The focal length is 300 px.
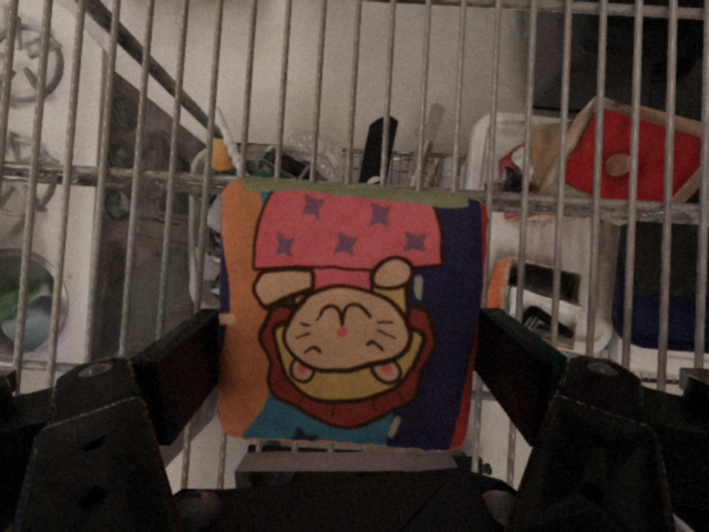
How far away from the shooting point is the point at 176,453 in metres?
0.707

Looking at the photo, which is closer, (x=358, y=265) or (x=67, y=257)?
(x=358, y=265)

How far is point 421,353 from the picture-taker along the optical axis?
0.088 metres

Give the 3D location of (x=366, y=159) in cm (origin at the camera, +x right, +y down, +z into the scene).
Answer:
(2.5, -22.6, 64.2)

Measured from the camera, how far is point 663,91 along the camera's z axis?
49.9 cm

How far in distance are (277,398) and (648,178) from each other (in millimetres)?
453

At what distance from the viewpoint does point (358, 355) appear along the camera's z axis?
3.48 inches

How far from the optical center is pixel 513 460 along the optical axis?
0.167 metres

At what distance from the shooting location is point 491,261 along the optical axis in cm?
58.8

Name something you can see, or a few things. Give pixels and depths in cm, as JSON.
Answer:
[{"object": "colourful toy cube", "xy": [328, 315], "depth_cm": 9.0}]

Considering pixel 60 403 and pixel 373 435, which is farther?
pixel 373 435

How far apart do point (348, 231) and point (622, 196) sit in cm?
42.9

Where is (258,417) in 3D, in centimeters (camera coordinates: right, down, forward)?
(-2.8, 4.5, 9.0)

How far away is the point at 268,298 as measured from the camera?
9.0 centimetres

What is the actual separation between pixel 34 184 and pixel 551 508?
0.258 metres

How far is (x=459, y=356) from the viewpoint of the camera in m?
0.088

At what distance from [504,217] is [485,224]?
0.570 metres

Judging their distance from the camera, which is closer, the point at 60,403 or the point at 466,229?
the point at 60,403
